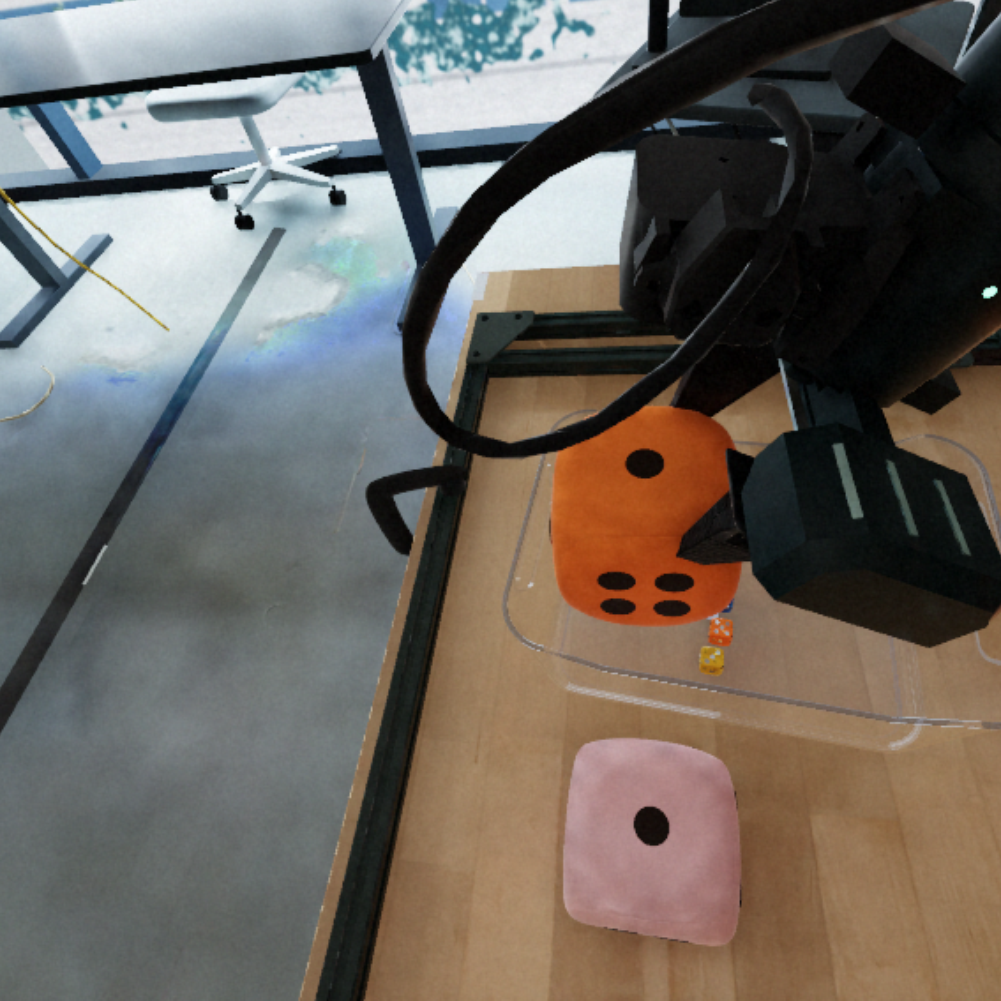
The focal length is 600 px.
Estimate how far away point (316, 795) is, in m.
1.094
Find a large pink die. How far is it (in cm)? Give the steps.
Pixel: (641, 793)
Endpoints: (565, 832), (739, 848)
Apparent size = sqrt((739 - 565)**2 + (848 - 832)**2) = 175 px
True size ~ 7.9 cm
Distance = focal length * true size / apparent size = 600 * 7.9 / 175 = 27.1 cm
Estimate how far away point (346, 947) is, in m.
0.318
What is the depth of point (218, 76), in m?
1.327
